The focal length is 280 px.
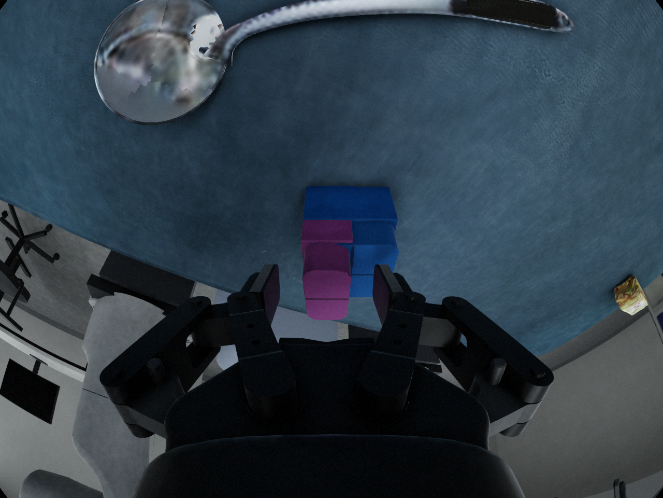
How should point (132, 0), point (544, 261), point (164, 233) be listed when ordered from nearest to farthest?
point (132, 0) → point (164, 233) → point (544, 261)

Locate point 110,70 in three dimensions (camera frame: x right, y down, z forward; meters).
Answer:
(-0.114, -0.091, 0.092)

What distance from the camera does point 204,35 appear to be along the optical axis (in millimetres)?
117

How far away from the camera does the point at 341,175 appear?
0.197 metres

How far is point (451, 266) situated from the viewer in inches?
11.01

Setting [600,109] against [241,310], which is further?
[600,109]

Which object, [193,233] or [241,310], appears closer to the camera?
[241,310]

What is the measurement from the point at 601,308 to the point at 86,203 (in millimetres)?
894

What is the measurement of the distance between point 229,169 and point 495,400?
20.3 centimetres

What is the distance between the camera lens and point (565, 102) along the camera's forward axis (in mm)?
137

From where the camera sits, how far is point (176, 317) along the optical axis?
0.092 meters

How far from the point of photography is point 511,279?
0.998 feet

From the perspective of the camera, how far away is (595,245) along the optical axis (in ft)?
0.841

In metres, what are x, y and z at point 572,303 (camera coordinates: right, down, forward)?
(0.440, 0.099, 0.375)

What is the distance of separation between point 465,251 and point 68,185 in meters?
0.405

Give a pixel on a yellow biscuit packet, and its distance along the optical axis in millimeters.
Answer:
[633, 292], 298 millimeters

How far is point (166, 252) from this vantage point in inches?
10.21

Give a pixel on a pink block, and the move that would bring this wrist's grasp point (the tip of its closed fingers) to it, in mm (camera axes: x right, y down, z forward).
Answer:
[321, 296], offset (-3, 11, 20)

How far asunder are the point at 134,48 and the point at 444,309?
0.203m
